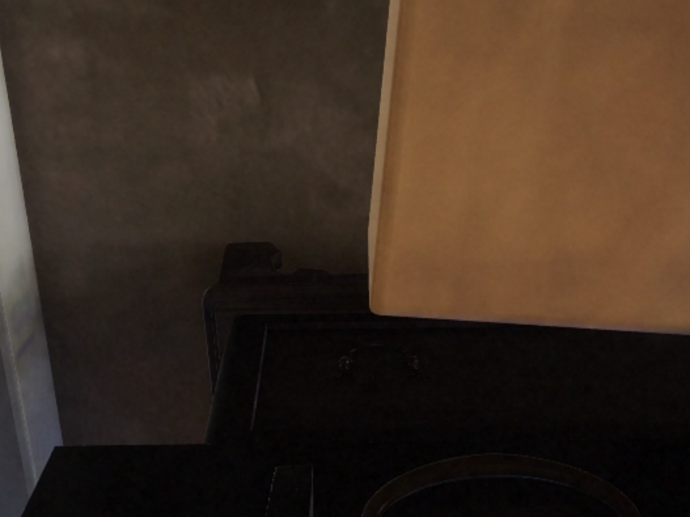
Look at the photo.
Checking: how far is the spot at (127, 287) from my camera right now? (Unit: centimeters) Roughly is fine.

~93 centimeters

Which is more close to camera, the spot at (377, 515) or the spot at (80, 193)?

the spot at (377, 515)

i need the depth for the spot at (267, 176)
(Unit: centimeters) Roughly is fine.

~87 centimeters

